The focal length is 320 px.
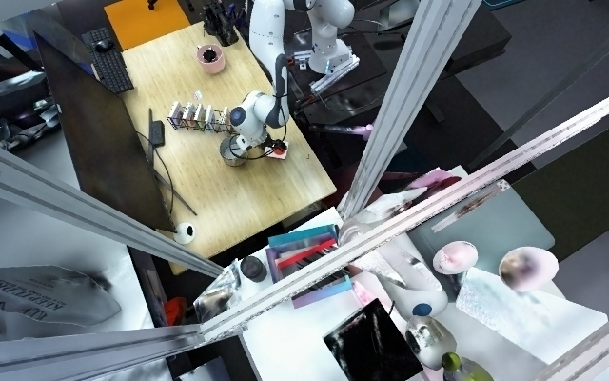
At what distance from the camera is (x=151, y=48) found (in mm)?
1694

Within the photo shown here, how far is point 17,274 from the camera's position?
1005 millimetres

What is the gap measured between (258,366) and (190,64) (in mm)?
1442

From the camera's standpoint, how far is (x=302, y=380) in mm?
1195

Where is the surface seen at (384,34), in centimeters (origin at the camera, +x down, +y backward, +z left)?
(-86.1, -178.3, -44.5)

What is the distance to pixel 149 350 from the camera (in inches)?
18.05

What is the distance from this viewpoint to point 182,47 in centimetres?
169.8

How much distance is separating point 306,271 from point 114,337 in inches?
17.20

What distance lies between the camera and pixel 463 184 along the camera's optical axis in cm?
84.1

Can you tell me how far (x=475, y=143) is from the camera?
235.6 cm

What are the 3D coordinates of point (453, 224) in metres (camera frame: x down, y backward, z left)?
(0.139, -1.329, -0.614)

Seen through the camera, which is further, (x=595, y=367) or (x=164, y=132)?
(x=164, y=132)

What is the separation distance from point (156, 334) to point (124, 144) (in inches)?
38.67

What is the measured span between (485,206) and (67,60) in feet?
5.729

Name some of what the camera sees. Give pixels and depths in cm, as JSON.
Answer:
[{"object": "black monitor", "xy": [105, 135], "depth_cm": 115.7}, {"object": "grey plastic sack", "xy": [29, 286], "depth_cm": 99.3}, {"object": "black block", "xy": [159, 137], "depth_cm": 146.8}, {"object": "pink mug", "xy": [210, 66], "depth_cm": 156.5}, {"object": "black keyboard", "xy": [116, 74], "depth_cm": 154.2}]

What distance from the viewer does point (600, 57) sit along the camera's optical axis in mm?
1284

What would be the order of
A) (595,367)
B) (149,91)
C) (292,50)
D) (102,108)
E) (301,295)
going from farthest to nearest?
1. (292,50)
2. (149,91)
3. (102,108)
4. (301,295)
5. (595,367)

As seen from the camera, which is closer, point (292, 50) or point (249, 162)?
point (249, 162)
